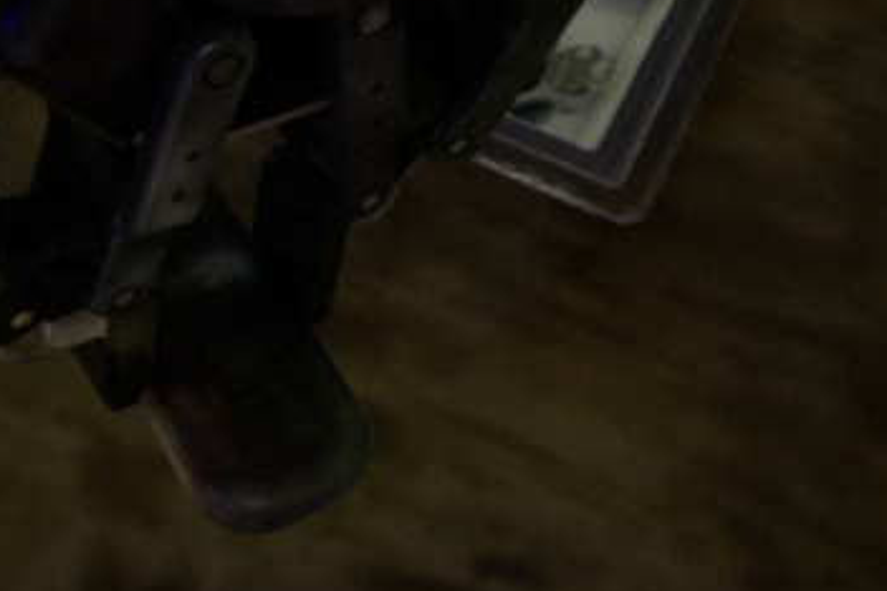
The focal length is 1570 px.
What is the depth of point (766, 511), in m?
0.370
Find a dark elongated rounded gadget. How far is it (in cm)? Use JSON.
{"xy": [221, 428], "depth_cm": 28.5}
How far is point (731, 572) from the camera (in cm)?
35.8
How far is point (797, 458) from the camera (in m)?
0.382
